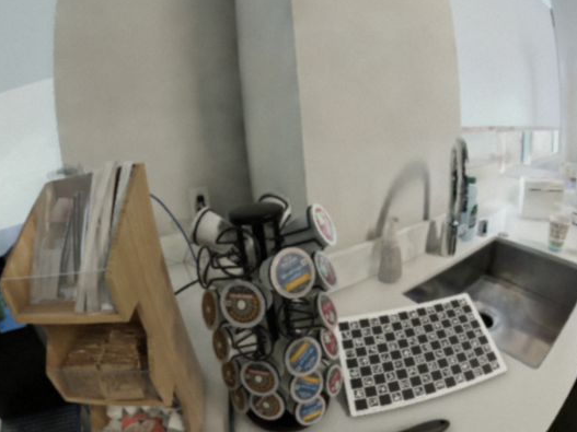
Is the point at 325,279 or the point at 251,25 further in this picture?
the point at 251,25

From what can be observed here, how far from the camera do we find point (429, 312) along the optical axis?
522mm

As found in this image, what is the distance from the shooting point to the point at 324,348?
0.36m

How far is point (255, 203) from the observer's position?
0.35 meters

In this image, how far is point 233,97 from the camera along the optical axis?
37.34 inches

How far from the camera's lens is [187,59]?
2.775 feet

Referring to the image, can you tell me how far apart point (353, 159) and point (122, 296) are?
1.932 feet

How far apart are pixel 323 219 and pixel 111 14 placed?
38.24 inches

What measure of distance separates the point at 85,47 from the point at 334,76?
0.79 m

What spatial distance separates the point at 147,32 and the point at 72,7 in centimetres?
30.2

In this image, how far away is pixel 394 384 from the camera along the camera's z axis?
417mm

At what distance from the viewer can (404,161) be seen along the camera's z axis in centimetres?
77.5

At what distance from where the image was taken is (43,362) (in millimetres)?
323

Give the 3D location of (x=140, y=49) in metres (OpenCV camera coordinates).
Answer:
(-0.485, -0.527, 0.770)

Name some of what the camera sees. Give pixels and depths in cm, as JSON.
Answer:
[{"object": "coffee pod carousel", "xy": [239, 214], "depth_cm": 31.7}, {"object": "checkered calibration board", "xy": [372, 355], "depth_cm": 46.8}]

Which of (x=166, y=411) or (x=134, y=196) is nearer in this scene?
(x=134, y=196)

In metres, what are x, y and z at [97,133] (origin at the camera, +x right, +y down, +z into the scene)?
(-0.610, -0.253, 0.787)

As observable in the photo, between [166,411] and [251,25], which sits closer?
[166,411]
